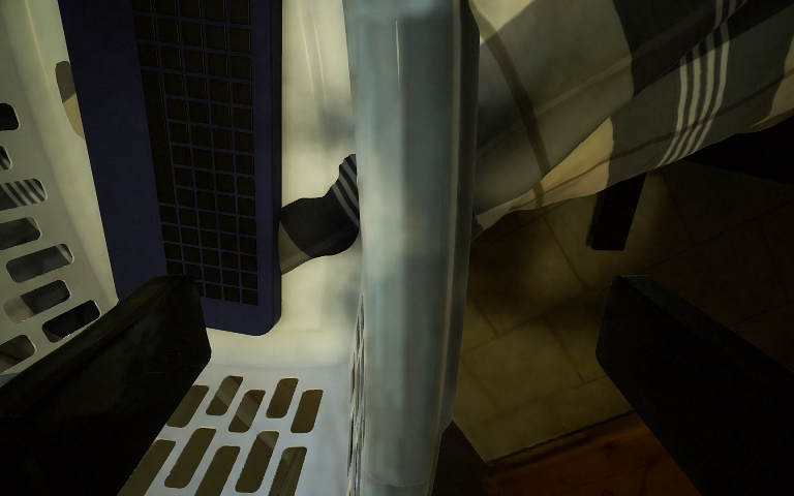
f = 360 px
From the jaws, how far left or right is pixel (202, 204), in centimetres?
Roughly 18.0 centimetres left.
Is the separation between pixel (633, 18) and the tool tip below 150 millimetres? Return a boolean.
false
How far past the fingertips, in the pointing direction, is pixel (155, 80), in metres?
0.244 metres along the approach axis.
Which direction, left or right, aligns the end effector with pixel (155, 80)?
The answer is left.
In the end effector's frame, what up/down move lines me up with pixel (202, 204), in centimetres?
Move the gripper 4.7 centimetres down.
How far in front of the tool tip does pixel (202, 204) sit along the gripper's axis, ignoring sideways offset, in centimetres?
Estimated 24.1 centimetres.
